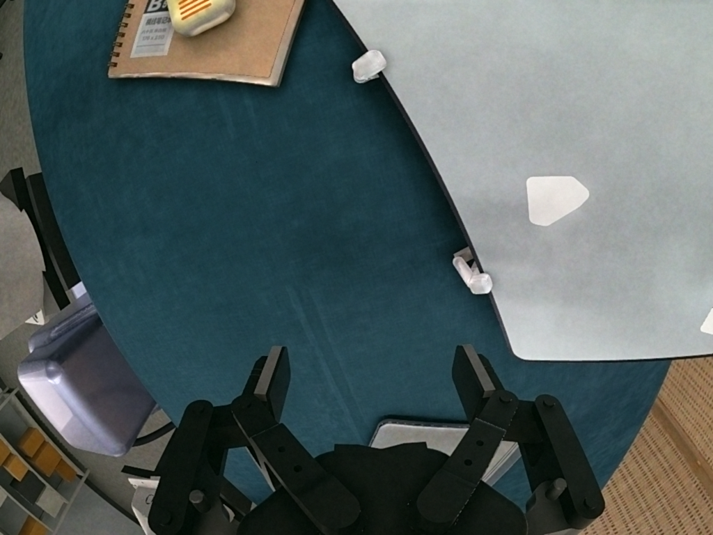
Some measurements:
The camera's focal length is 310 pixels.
Question: What's the length of the vector from the white stand at 476,282 to the point at 473,336 (inches)?
Answer: 3.6 in

Question: From where this photo was taken, how far away is the white stand at 476,282 (inches)?
Answer: 7.0 in

Question: distance camera the point at 73,369
I need it in inches.
Answer: 11.8 in

Question: The point at 200,301 and the point at 627,384: which is further from the camera?
Answer: The point at 627,384

Question: I need to know if the point at 473,336 is closer than 7 in to the camera.
Answer: No

